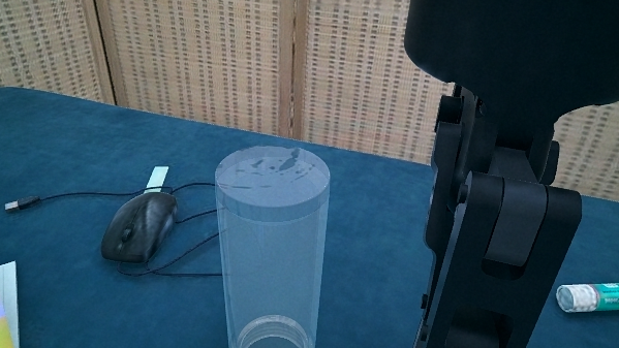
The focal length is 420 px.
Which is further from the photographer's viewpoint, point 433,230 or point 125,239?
point 125,239

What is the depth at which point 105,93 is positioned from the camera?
3.592ft

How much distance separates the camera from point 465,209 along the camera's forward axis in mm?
99

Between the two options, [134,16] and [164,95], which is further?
[164,95]

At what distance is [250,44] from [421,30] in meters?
0.89

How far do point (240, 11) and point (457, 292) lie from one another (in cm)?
92.7

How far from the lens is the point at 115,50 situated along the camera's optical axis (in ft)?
3.46

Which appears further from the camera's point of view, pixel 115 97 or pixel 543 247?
pixel 115 97

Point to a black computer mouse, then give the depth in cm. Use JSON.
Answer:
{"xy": [131, 222], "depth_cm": 43.9}

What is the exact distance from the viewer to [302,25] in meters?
0.90

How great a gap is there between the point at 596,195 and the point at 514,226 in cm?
97.2

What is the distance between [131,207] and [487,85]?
421mm

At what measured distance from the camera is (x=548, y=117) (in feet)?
0.37

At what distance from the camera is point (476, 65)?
11.3 centimetres

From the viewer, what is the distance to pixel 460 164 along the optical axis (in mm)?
135

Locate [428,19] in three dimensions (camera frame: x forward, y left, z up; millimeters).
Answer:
(122, -35, 45)

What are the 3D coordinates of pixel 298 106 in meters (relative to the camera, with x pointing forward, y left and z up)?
(1.006, 0.027, 0.162)

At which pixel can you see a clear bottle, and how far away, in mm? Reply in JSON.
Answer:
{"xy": [276, 255], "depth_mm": 234}

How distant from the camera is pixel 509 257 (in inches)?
3.98
